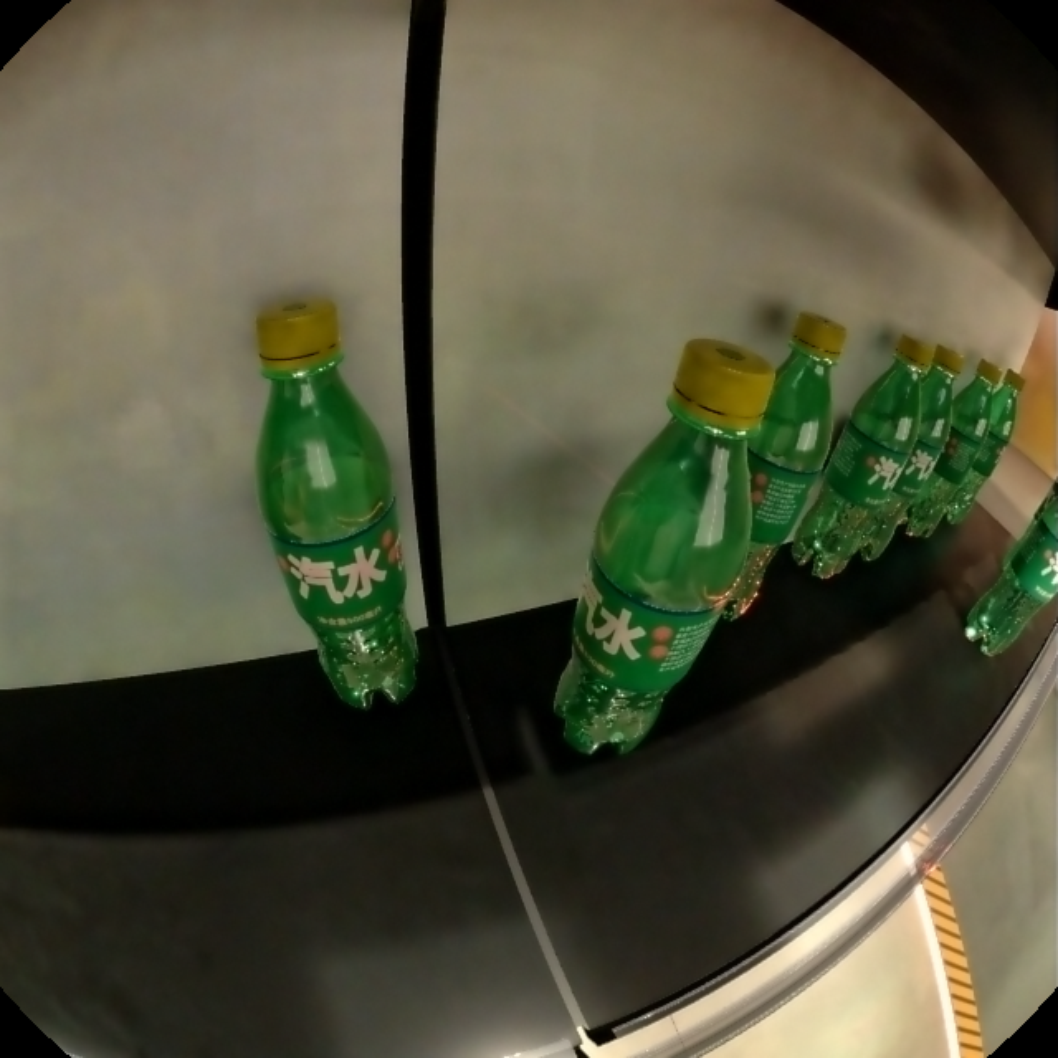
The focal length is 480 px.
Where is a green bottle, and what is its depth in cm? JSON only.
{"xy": [662, 587], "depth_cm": 15.9}
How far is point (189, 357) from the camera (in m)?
0.162
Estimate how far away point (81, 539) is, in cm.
18.6
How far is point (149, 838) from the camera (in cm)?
18.0
